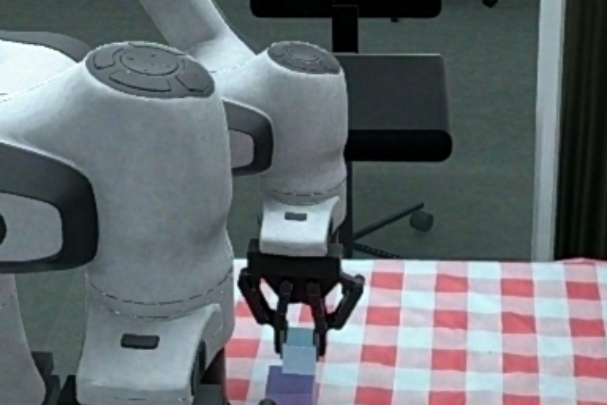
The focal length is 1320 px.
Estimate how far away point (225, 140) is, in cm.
74.0
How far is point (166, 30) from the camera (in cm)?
134.1
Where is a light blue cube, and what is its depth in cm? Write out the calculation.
Position in the image: (305, 358)
Endpoints: (299, 327), (299, 374)
Span in the image = 374 - 327 = 47 px
Physical span ≈ 4.9 cm
Depth = focal length * physical span / span in the image = 1320 * 4.9 / 47 = 137.6 cm
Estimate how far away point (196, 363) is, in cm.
74.3
